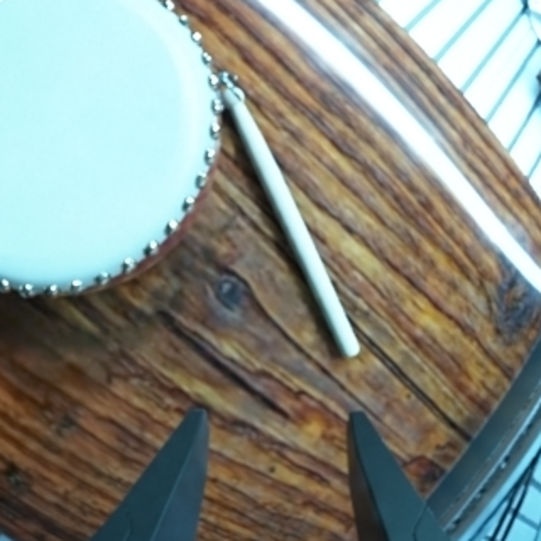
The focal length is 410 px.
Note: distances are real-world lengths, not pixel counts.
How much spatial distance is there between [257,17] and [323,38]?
0.189ft

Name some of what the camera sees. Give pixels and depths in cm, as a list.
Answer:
- wooden drumstick (300,245): 29.7 cm
- drum (112,88): 16.2 cm

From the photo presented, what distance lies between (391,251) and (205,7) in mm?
254

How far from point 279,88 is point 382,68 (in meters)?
0.098

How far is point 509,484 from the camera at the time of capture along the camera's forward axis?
31.3cm

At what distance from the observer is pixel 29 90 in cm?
15.3

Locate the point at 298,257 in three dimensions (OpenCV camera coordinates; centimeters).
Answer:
(2.1, -0.9, 30.2)

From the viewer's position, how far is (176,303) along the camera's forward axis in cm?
29.7

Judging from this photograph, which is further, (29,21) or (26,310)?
(26,310)

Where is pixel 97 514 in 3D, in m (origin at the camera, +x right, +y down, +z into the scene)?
(-0.154, 0.212, 0.294)

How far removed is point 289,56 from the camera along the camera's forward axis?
29.8 centimetres

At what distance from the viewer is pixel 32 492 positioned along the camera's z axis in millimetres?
279

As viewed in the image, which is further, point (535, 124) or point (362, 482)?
point (535, 124)

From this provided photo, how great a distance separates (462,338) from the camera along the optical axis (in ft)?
1.183

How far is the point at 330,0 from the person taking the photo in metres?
0.301

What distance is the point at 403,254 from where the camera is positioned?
33.7cm

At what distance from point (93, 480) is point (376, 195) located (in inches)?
13.24

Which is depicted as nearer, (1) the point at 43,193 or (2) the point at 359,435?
(2) the point at 359,435
